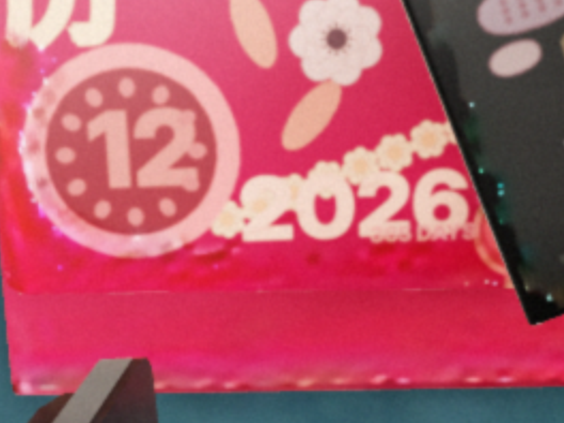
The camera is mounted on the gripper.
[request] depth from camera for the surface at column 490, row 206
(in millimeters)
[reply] Estimated at 176 millimeters.
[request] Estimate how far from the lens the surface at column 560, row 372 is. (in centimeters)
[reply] Roughly 24.5 centimeters.
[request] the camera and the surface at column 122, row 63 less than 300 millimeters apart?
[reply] yes
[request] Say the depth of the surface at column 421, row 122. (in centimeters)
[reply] Looks like 22.5 centimeters.
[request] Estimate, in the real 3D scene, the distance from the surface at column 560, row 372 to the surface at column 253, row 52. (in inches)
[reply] Looks like 4.5 inches.
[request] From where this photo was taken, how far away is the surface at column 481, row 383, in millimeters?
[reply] About 248 millimeters from the camera.
